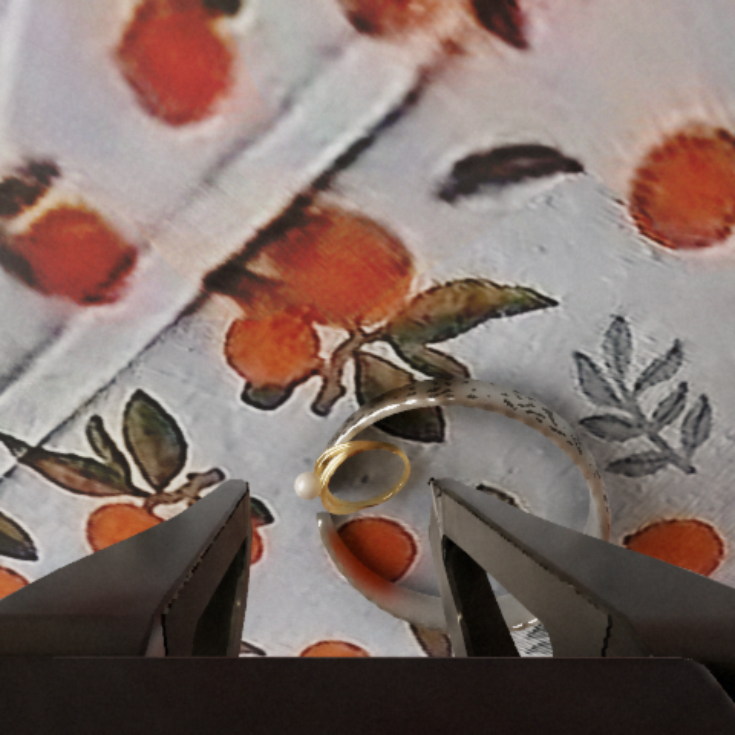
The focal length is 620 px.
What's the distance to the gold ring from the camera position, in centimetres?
13.4
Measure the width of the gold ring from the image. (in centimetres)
2.6
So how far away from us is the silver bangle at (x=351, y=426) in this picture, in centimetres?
13.5
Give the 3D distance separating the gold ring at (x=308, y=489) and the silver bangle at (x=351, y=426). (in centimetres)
1.7
